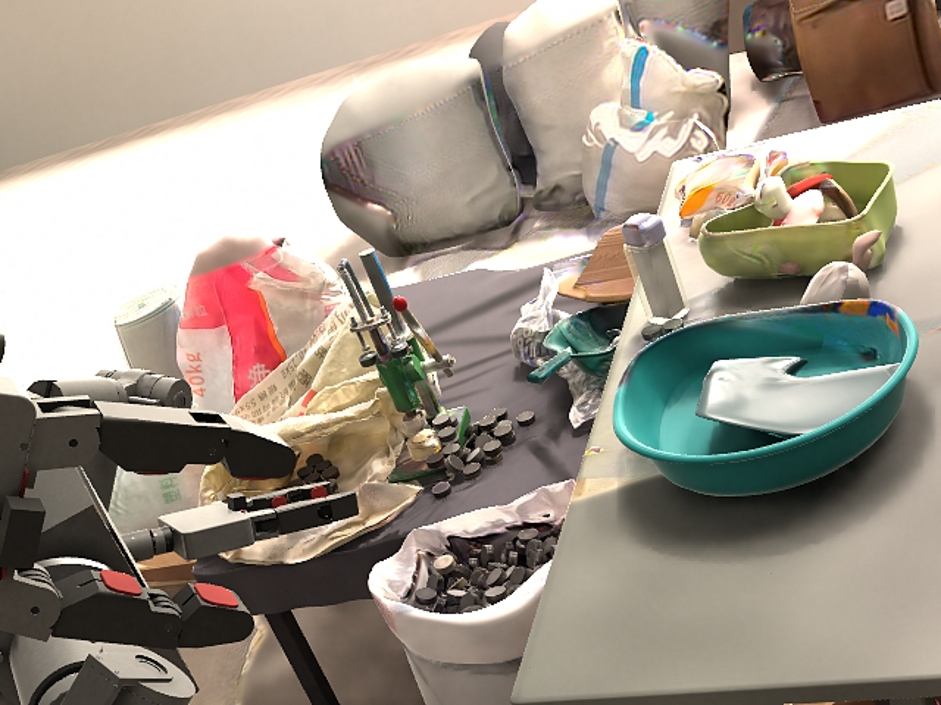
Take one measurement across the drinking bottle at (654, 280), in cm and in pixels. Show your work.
Real size ≈ 6.9 cm
Endpoints: (636, 286), (679, 272)
Apparent size = sqrt((679 - 636)^2 + (286 - 272)^2) = 45 px
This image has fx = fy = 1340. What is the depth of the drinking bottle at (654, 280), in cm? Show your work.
Depth = focal length * real size / apparent size = 1340 * 6.9 / 45 = 205.5 cm
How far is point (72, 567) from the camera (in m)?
1.245
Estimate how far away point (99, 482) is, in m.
2.038
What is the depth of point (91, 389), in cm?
190.6
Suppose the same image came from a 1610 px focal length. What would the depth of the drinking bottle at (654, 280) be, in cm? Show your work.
Depth = focal length * real size / apparent size = 1610 * 6.9 / 45 = 246.9 cm
